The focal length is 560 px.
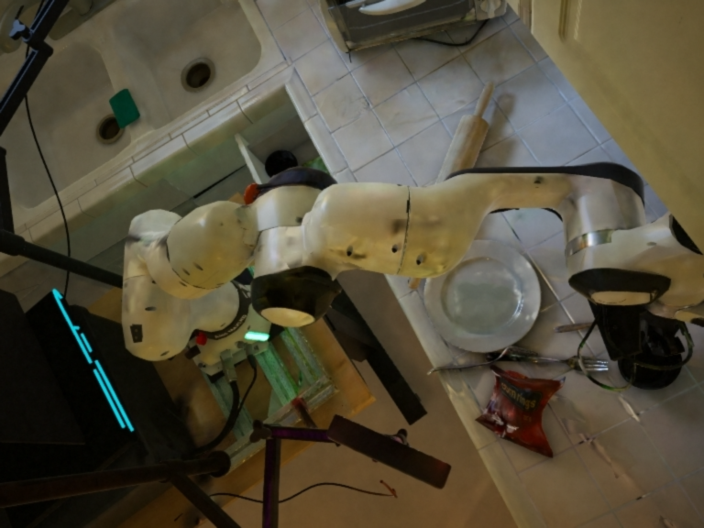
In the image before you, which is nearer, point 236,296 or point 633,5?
point 633,5

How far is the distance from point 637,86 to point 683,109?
0.189 ft

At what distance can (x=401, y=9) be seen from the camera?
1.062m

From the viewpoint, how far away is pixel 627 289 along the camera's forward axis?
654 mm

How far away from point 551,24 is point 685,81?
0.202m

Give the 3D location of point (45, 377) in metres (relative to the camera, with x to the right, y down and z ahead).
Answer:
(-0.586, 0.216, 1.077)

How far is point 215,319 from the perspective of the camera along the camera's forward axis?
41.48 inches

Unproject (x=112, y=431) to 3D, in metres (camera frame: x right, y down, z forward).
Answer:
(-0.446, 0.311, 1.048)

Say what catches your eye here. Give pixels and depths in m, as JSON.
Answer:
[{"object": "red snack bag", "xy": [511, 420], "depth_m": 0.954}, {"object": "green sponge", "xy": [126, 111], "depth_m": 1.447}, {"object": "white plate", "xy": [502, 283], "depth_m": 1.052}, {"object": "wooden rolling pin", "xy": [460, 148], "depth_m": 1.092}, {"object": "metal fork", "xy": [573, 362], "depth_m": 0.985}]

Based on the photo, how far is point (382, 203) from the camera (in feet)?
2.092

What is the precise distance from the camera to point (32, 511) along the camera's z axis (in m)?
1.051

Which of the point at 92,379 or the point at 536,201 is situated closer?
the point at 536,201

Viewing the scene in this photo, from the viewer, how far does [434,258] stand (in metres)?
0.643

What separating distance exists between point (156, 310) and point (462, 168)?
61.4 cm

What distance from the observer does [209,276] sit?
745mm

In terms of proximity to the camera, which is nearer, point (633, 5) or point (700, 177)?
point (633, 5)

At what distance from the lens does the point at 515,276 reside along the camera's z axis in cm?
104.3

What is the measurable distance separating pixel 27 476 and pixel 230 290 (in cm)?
52.3
